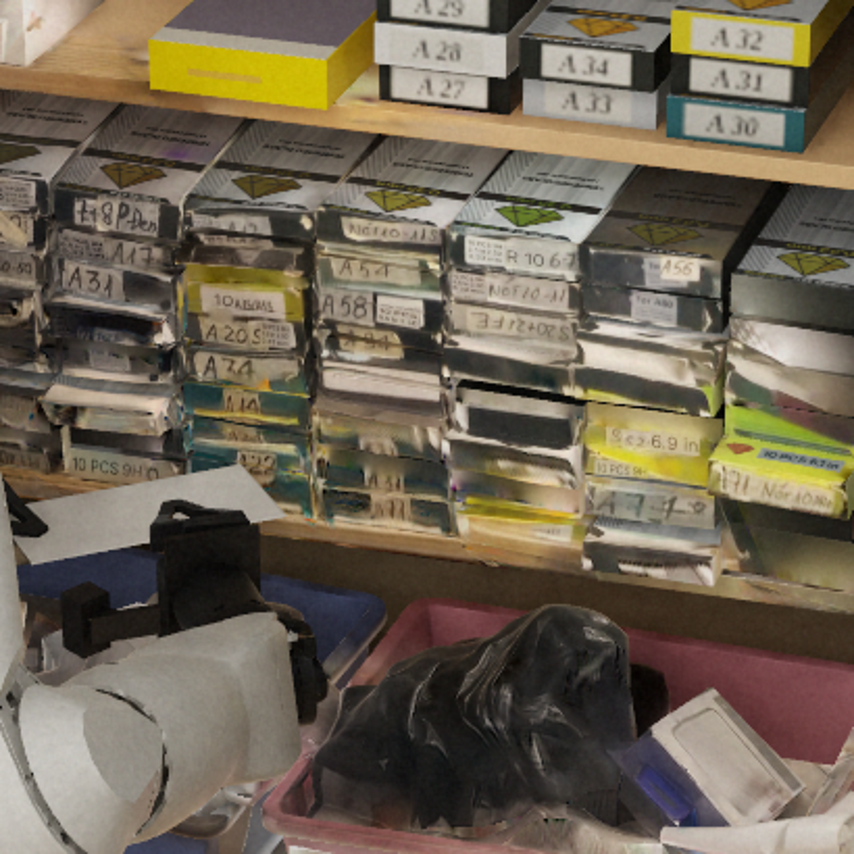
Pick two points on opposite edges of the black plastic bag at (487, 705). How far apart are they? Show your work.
Real span ≈ 14.8 cm
Edge pixels: (482, 637), (498, 830)
Span in pixels = √((498 − 482)² + (830 − 637)²) = 194 px
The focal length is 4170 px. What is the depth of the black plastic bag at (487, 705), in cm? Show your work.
Distance from the camera = focal length × real span / span in pixels = 4170 × 14.8 / 194 = 318.1 cm
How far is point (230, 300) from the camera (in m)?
3.02
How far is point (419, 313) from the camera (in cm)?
296.1
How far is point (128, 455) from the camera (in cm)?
311.7
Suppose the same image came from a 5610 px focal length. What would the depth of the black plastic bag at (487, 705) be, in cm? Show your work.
Distance from the camera = focal length × real span / span in pixels = 5610 × 14.8 / 194 = 428.0 cm
